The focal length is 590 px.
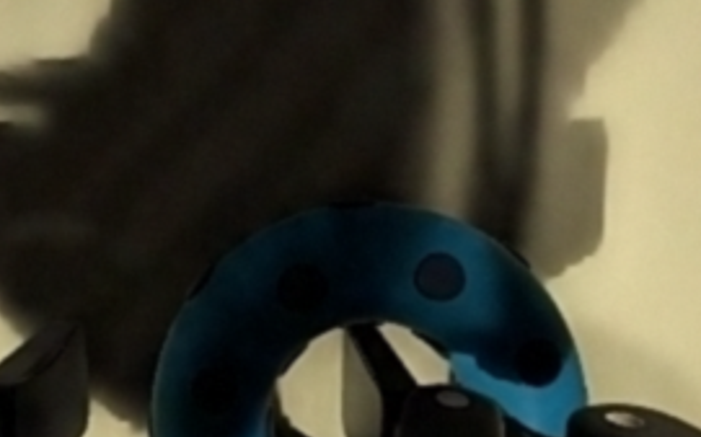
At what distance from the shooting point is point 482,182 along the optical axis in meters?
0.15

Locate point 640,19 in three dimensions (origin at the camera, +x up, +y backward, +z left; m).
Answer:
(0.046, -0.156, -0.065)

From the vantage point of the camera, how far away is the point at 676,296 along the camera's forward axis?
164mm

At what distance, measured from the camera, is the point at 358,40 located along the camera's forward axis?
0.14 metres

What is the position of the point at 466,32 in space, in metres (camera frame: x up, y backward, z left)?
(0.043, -0.148, -0.025)

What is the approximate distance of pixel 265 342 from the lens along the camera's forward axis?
11.7cm

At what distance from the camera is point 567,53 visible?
0.15 meters

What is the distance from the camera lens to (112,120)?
133 mm

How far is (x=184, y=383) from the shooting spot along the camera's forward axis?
115 mm

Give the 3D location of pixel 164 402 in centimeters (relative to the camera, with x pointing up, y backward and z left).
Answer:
(-3.9, -11.8, 4.0)

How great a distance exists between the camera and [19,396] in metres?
0.08

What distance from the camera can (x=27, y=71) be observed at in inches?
5.05
